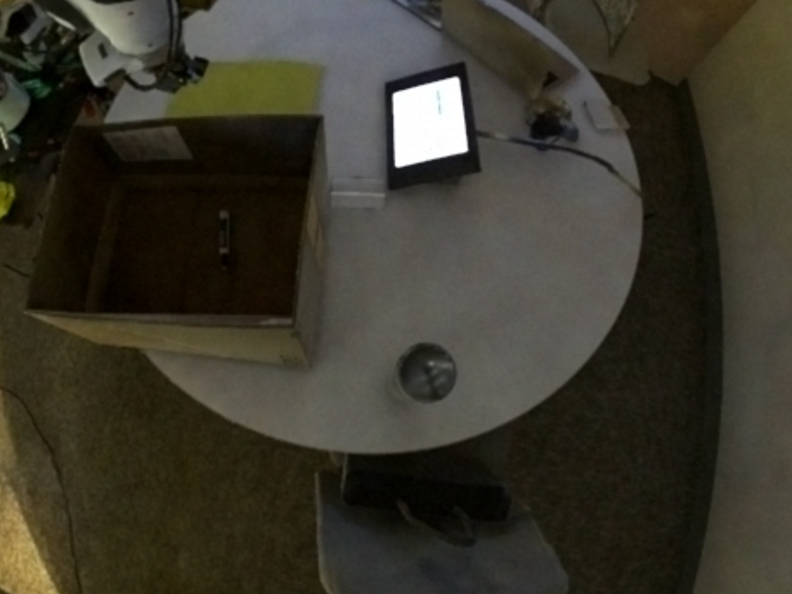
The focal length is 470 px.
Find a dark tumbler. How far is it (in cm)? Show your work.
Position in the image: (416, 374)
Opposite edges: (391, 373), (457, 373)
Apparent span = 457 - 391 = 66 px
Physical span: about 9.2 cm
Distance = focal length * physical span / apparent span = 470 * 9.2 / 66 = 65.5 cm
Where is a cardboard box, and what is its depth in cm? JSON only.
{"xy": [142, 276], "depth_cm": 86.8}
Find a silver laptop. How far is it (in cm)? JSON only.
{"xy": [538, 58], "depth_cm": 84.0}
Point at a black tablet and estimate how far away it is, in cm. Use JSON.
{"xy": [437, 106], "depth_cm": 89.9}
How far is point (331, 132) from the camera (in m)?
0.956
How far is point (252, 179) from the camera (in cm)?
87.7
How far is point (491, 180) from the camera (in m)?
0.954
